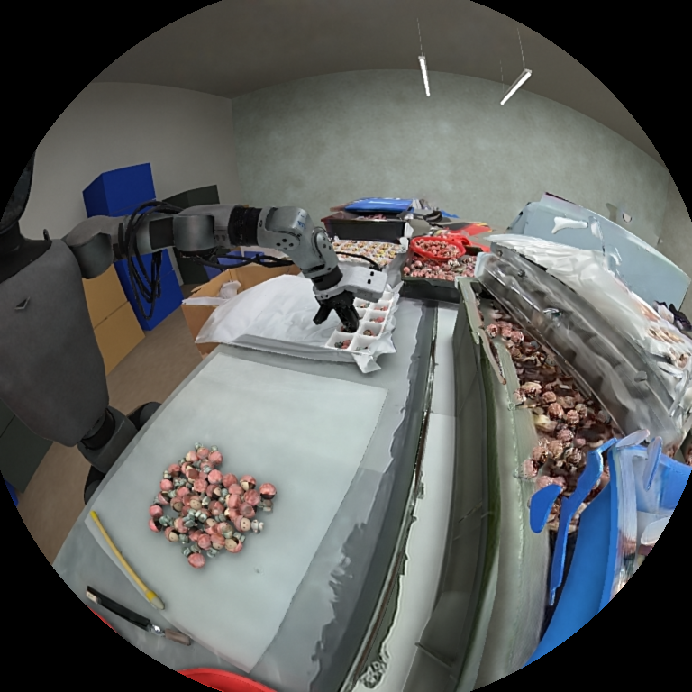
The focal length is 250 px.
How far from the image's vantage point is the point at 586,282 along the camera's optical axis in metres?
0.187

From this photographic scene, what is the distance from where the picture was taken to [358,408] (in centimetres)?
34.8

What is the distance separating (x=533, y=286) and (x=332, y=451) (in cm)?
34.8

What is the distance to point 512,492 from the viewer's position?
0.149 m

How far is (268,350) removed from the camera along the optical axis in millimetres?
458

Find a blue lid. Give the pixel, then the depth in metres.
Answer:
[384,207], 1.145 metres

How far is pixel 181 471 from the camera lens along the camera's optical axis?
25.8cm

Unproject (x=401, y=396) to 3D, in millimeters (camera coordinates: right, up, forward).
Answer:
(82, -75, 362)

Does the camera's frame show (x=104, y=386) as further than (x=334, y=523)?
Yes

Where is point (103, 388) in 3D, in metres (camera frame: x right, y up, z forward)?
(-0.407, -0.072, 0.281)

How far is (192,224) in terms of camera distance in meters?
0.265

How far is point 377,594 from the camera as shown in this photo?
0.157 metres

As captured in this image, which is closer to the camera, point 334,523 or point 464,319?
point 334,523

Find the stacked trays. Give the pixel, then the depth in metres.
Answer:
(592, 359), 0.178 metres

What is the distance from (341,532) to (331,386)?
216 millimetres

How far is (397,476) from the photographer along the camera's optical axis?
264mm

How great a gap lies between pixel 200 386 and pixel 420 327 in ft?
1.433

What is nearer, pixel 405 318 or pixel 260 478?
pixel 260 478

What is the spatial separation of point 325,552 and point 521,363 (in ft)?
1.029

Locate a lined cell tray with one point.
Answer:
(387,345)
